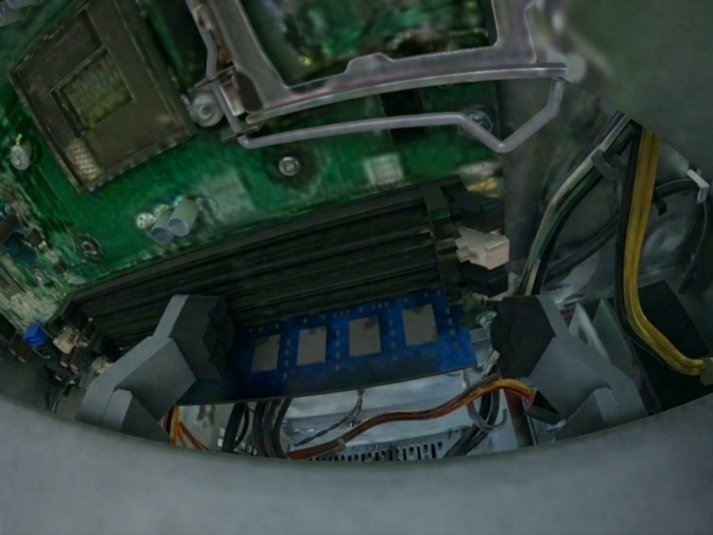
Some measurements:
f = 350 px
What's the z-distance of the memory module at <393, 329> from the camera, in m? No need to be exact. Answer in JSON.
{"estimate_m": 0.09}

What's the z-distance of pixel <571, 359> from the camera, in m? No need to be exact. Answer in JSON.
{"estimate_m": 0.07}

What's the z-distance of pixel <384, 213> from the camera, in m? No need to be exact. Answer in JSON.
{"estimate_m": 0.08}

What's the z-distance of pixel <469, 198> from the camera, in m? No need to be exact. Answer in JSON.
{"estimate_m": 0.07}

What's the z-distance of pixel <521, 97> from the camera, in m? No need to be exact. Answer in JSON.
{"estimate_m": 0.08}

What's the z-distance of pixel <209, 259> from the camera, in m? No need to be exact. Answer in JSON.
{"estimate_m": 0.09}

